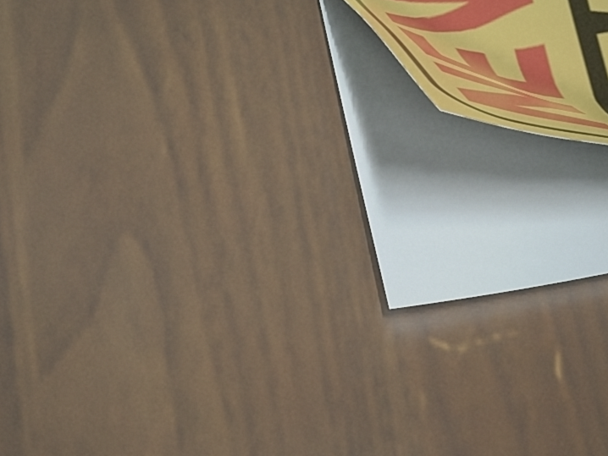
[request] How far away from the viewer does the surface at (457, 46) sit?
[reply] ~69.0cm.
[request] Compute the norm of the vector from the surface at (23, 266) to the surface at (229, 390).
[reply] ~5.6cm.
[request] The surface at (221, 370) — depth?
[reply] ~65.6cm.
